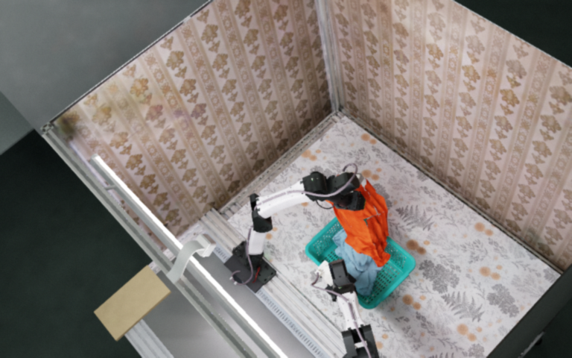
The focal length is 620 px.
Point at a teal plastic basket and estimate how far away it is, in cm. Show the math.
Position in the image: (409, 261)
Opposite edges: (372, 308), (402, 248)
Size in the image = √((402 − 372)² + (308 − 248)²) = 67 px
Actual size ≈ 25.3 cm
Depth = focal length × actual size ÷ size in the image = 620 × 25.3 ÷ 67 = 234.1 cm
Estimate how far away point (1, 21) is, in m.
2.509
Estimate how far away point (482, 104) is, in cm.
196.8
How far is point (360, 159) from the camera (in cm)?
262.1
